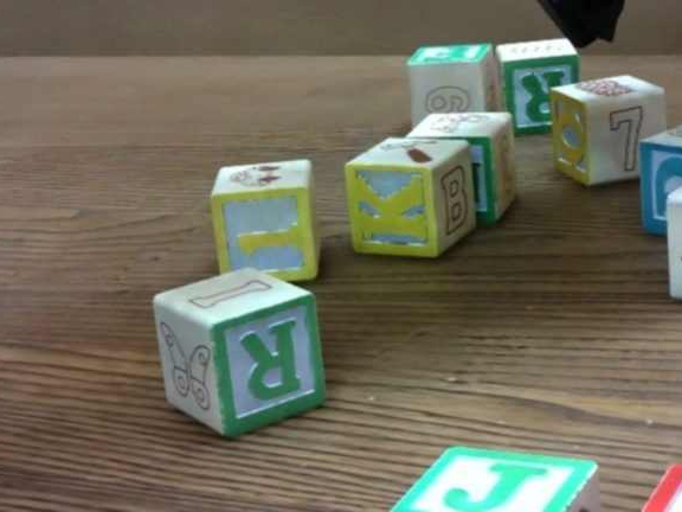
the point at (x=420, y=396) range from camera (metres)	0.422
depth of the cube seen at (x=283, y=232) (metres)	0.510
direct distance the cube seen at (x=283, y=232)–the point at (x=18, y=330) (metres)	0.083
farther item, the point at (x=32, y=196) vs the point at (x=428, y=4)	point at (x=428, y=4)
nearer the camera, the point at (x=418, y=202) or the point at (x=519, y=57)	point at (x=418, y=202)
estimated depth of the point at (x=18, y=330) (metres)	0.501
